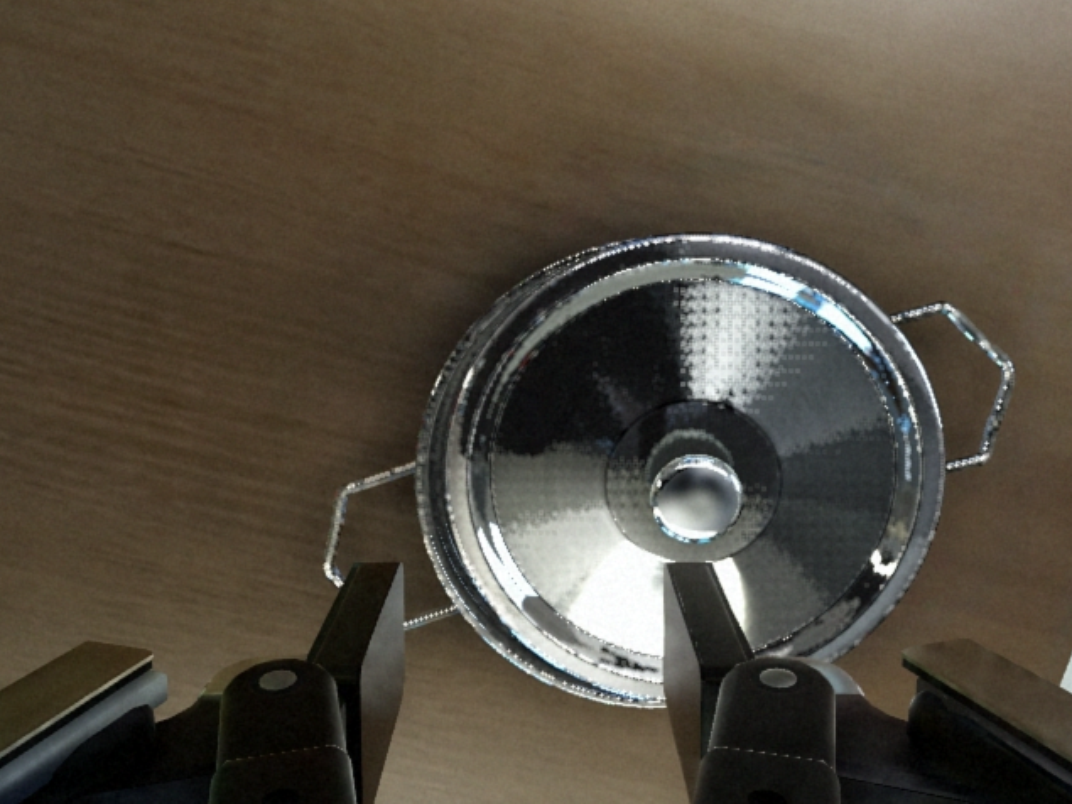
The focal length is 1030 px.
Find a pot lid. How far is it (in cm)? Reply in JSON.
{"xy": [750, 445], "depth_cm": 20.1}
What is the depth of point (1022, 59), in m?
0.217
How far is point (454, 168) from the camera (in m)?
0.223
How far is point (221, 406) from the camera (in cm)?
23.5
